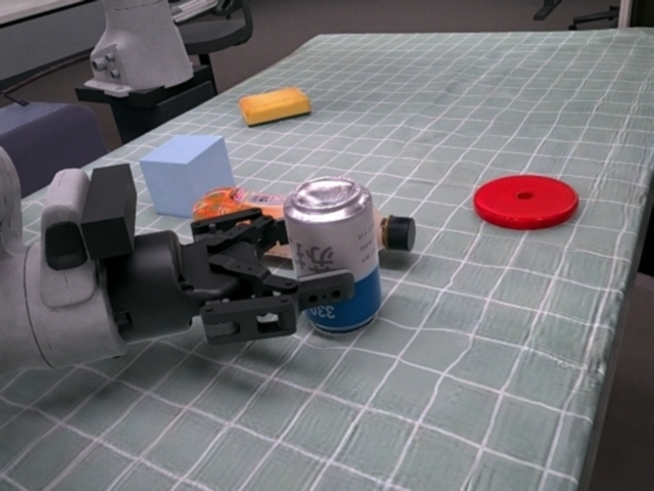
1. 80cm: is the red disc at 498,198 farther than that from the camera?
no
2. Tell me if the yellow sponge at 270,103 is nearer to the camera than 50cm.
no
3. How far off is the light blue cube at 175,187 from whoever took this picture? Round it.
roughly 67cm
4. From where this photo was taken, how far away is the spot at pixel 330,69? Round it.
roughly 115cm
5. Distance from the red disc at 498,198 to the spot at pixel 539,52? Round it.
roughly 58cm
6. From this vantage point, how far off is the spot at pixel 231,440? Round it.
roughly 40cm
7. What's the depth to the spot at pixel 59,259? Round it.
roughly 38cm
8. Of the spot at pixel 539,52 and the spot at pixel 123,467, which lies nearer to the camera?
the spot at pixel 123,467
